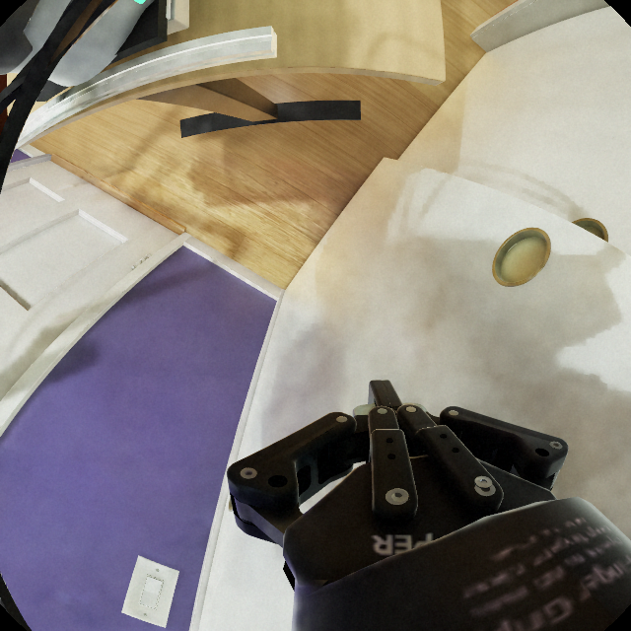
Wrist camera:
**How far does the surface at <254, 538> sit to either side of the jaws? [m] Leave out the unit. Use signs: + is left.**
+0.125

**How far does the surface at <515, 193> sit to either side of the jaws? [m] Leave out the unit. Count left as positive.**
-0.217

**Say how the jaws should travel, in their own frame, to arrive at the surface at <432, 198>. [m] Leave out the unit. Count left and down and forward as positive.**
(-0.138, -0.188, +0.283)

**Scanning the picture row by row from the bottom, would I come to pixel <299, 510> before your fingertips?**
yes

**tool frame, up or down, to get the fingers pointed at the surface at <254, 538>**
down

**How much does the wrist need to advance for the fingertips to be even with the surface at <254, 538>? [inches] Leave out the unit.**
4.3

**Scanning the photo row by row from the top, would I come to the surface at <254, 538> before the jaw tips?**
no

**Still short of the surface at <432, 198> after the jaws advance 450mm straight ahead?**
no

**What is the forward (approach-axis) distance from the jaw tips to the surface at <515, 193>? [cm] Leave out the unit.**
17.0

